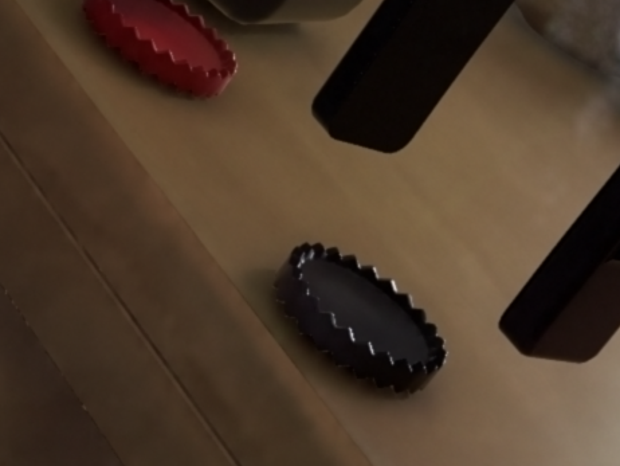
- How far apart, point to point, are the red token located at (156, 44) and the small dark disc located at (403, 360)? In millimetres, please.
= 92
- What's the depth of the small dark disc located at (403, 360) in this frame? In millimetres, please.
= 330
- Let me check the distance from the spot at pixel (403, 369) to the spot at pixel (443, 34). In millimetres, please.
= 57
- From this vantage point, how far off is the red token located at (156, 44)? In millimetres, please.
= 386
